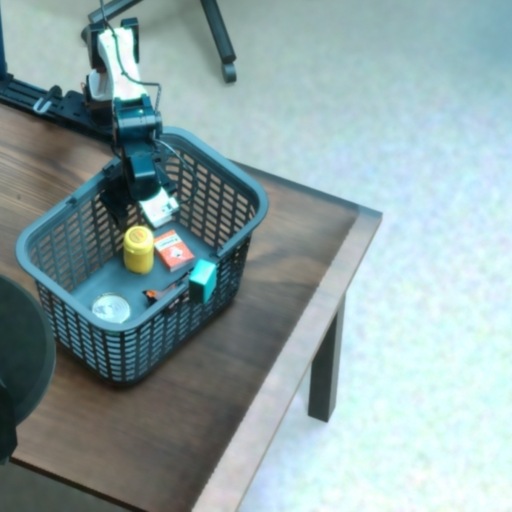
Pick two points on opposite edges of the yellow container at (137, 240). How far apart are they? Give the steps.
Actual span ≈ 5.5 cm
Edges: (124, 250), (153, 250)
Span in the image = 153 − 124 = 29 px
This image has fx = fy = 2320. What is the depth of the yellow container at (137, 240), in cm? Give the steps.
Depth = focal length × actual span / span in the image = 2320 × 5.5 / 29 = 440.0 cm
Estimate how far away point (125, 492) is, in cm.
423.4
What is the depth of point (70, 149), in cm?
471.1
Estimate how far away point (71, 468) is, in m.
4.263
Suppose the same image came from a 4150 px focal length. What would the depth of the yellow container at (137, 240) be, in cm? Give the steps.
Depth = focal length × actual span / span in the image = 4150 × 5.5 / 29 = 787.1 cm
